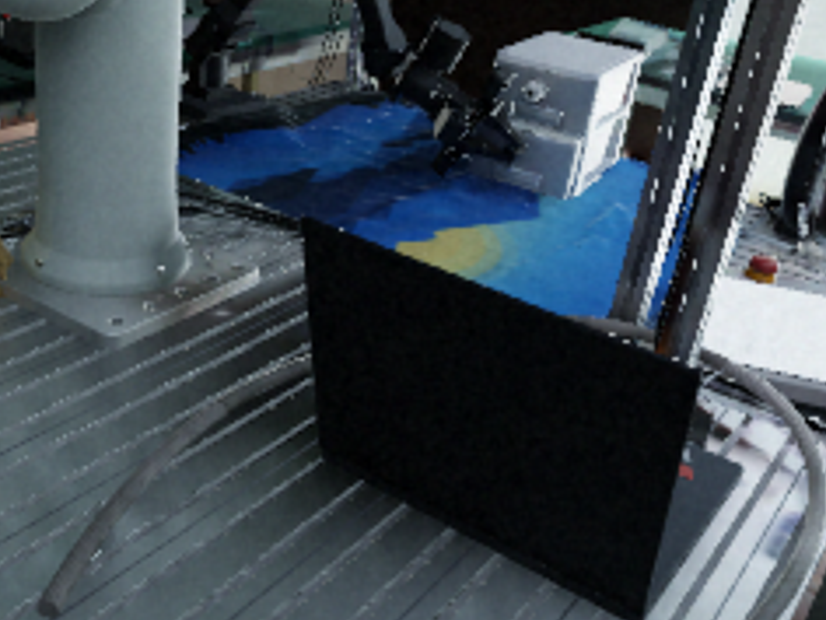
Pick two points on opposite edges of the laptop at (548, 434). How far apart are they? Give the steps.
Physical span ≈ 34.6 cm
Edges: (308, 306), (711, 521)
Apparent span = √((711 - 308)² + (521 - 306)²) = 457 px
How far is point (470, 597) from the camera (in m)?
0.686
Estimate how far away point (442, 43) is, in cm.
150.8
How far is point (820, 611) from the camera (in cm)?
193.5
